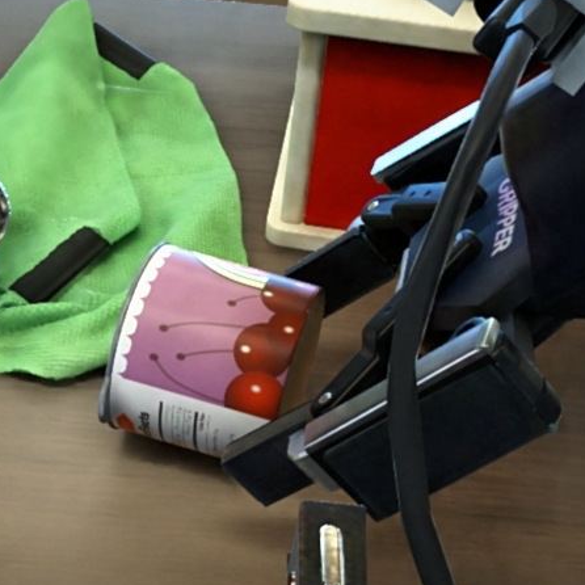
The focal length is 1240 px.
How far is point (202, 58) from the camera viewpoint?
66.2cm

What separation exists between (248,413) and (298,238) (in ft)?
0.501

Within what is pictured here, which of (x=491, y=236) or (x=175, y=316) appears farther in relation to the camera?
(x=175, y=316)

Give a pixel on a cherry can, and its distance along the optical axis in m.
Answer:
[209, 318], 0.389 m

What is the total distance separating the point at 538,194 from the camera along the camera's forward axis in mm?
317

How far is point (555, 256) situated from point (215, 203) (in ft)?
0.774

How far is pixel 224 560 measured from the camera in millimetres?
390

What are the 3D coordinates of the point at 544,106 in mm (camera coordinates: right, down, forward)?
(65, -48, 324)

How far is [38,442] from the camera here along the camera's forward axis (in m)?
0.423

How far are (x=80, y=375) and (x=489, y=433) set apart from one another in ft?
0.625

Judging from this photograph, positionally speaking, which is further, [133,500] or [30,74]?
[30,74]

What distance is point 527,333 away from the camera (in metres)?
0.326

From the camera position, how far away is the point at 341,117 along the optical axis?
496mm

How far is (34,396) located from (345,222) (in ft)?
0.514

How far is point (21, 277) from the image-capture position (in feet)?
1.562

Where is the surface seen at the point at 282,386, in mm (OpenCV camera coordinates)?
(-3, 29, 383)

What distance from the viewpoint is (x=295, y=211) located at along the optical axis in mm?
524
